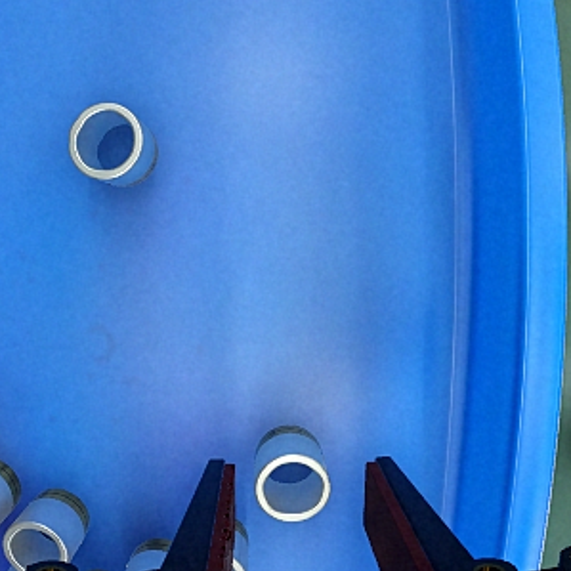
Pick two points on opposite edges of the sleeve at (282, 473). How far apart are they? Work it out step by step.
Actual size ~ 2.2 cm
Endpoints: (253, 473), (328, 473)
Size in pixels = 328 - 253 = 75 px
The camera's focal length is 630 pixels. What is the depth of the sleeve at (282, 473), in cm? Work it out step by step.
Distance from the camera = focal length * actual size / size in pixels = 630 * 2.2 / 75 = 18.5 cm
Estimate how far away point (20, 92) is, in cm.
21.1
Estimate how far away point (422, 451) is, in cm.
20.7
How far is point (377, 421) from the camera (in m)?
0.208
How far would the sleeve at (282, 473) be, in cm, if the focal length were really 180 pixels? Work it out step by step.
Distance from the camera = focal length * actual size / size in pixels = 180 * 2.2 / 75 = 5.3 cm
